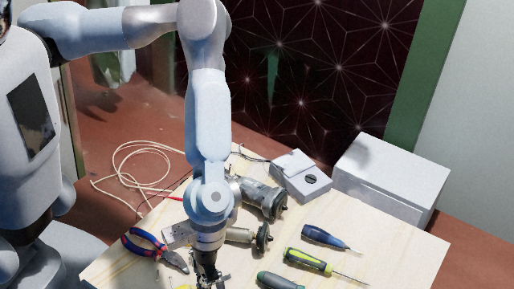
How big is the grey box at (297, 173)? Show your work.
Actual size: about 16.0 cm
Edge pixels: (279, 156), (321, 195)
Size in the image = sqrt((321 - 279)^2 + (195 - 156)^2) = 57 px
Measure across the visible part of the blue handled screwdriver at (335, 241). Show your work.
Actual size: about 15.9 cm
Edge pixels: (302, 228), (362, 252)
Size in the image = sqrt((362 - 302)^2 + (252 - 228)^2) = 65 px
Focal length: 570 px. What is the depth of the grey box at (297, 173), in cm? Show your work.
Depth = focal length * actual size / size in the image = 570 * 16.0 / 57 = 160.0 cm
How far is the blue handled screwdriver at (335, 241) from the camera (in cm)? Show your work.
Depth = focal length * actual size / size in the image = 570 * 15.9 / 65 = 139.4 cm
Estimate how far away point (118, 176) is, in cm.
223.7
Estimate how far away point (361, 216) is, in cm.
151.4
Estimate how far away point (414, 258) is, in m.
1.422
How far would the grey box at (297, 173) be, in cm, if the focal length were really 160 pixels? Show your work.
Depth = focal length * actual size / size in the image = 160 * 16.0 / 57 = 44.9 cm
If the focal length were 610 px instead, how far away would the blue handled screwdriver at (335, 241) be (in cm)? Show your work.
Depth = focal length * actual size / size in the image = 610 * 15.9 / 65 = 149.2 cm
